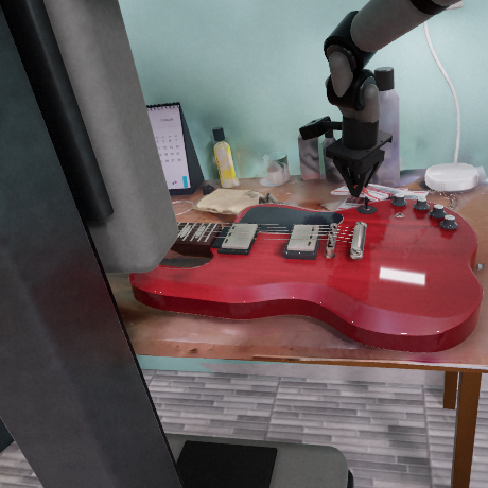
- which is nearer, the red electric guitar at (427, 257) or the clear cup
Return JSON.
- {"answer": "red electric guitar"}
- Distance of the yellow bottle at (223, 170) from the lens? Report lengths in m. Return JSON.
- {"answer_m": 1.030}
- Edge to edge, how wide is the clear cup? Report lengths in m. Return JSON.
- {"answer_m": 0.046}
